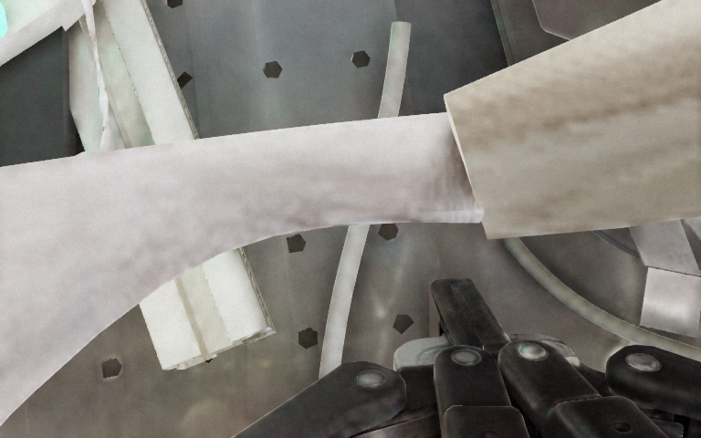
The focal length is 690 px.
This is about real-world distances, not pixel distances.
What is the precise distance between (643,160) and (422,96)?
17.7 centimetres

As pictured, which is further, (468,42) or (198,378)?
(468,42)

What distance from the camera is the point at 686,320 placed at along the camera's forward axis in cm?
19.6

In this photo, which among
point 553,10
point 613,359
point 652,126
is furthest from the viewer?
point 553,10

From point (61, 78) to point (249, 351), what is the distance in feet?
0.266

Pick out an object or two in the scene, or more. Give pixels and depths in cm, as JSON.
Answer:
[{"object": "headset", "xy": [606, 156], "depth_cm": 3.7}]

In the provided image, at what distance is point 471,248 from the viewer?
0.201 meters

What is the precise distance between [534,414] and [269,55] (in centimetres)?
12.7

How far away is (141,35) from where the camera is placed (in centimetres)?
17.1

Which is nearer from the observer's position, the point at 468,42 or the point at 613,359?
the point at 613,359

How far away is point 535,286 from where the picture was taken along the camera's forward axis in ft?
0.655

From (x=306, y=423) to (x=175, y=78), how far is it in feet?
0.381

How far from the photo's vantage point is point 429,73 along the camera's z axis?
0.213 meters

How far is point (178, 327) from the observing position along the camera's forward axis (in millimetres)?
155

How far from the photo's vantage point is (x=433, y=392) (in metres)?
0.125

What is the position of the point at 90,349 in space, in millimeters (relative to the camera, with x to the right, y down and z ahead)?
(-67, 33, 178)

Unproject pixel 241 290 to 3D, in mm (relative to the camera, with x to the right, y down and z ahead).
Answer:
(-25, 16, 158)

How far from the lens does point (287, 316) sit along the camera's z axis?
182mm
